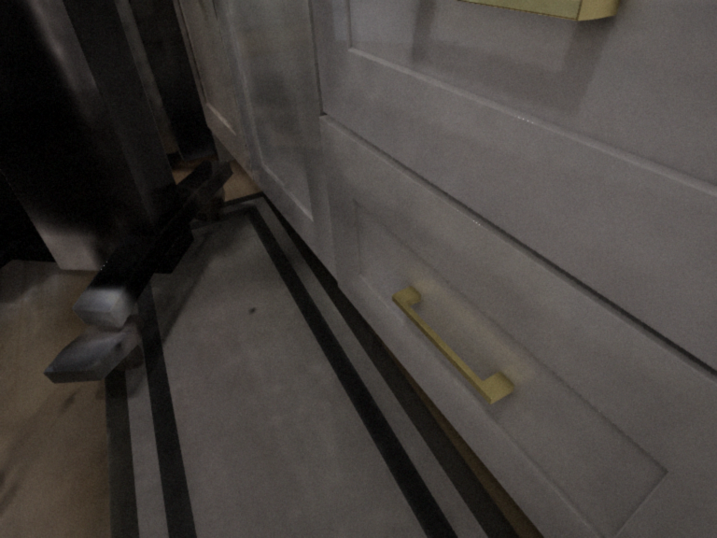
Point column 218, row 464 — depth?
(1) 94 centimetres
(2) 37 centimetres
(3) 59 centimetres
(3)
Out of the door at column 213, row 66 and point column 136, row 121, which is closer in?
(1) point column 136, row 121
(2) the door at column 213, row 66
(1)
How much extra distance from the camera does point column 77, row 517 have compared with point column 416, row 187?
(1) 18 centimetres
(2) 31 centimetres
(1)
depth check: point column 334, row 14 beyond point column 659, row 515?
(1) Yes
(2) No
(1)
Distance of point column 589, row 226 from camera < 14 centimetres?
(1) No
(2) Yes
(1)
